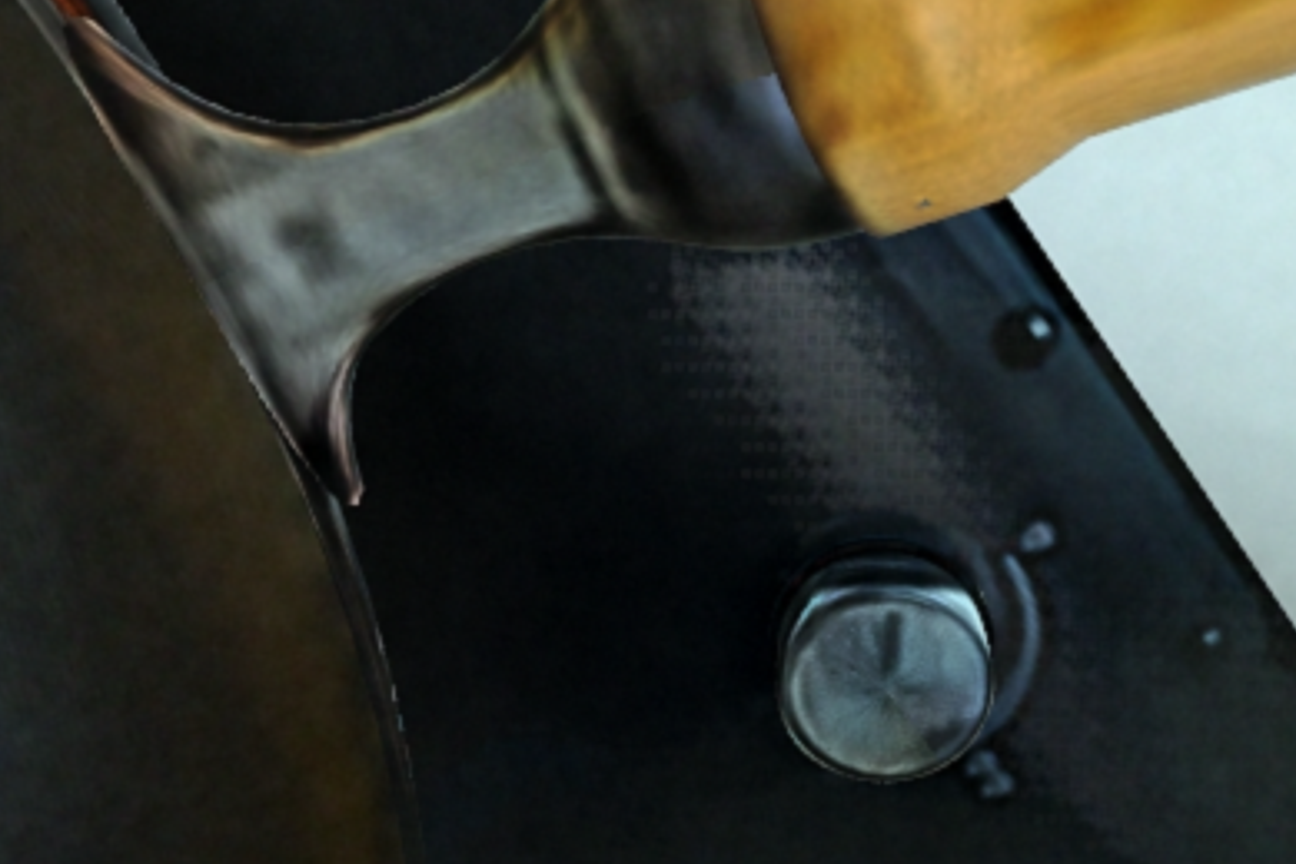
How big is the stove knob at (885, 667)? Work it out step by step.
True size ≈ 4.3 cm
Edge pixels: (885, 552), (885, 780)
Apparent size = 780 - 552 = 228 px
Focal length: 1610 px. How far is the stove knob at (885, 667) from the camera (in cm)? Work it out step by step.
Depth = focal length * true size / apparent size = 1610 * 4.3 / 228 = 30.4 cm
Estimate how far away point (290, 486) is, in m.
0.174
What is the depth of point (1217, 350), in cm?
30.0
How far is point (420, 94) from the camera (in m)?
0.285
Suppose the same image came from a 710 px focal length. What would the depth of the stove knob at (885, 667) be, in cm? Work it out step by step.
Depth = focal length * true size / apparent size = 710 * 4.3 / 228 = 13.4 cm
